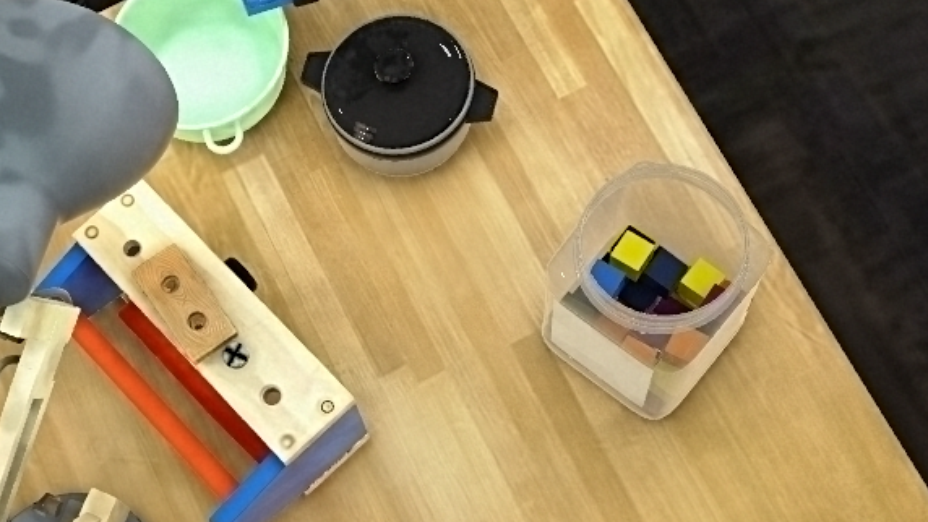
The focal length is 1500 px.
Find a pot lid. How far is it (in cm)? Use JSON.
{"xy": [372, 98], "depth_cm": 120.4}
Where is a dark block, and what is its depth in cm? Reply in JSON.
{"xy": [662, 269], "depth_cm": 115.4}
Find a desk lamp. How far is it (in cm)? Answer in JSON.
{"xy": [51, 101], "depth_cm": 87.2}
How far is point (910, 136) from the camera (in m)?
2.007
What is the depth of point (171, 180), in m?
1.286
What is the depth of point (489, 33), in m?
1.287
